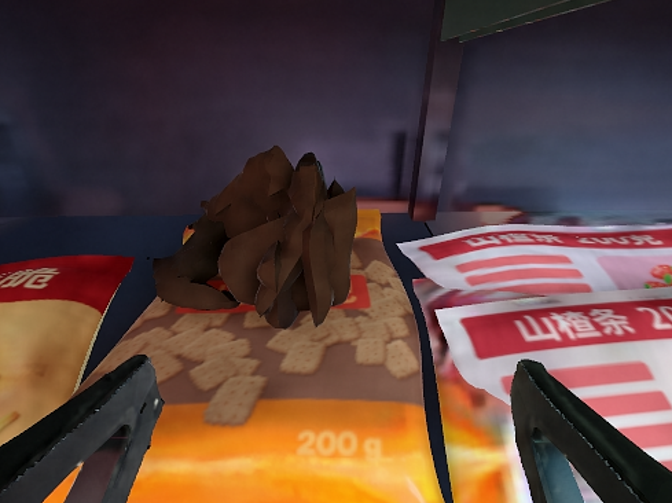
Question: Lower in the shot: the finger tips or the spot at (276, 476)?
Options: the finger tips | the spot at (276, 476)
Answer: the spot at (276, 476)

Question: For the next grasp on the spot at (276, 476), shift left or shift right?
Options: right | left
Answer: left

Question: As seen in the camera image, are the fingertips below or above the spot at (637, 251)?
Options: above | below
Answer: below

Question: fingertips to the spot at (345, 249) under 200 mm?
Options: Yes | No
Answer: Yes

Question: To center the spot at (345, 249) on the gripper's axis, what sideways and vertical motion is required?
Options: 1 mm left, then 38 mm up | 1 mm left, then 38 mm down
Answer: 1 mm left, then 38 mm down

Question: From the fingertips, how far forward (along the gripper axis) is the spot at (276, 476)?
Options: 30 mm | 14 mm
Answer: 30 mm

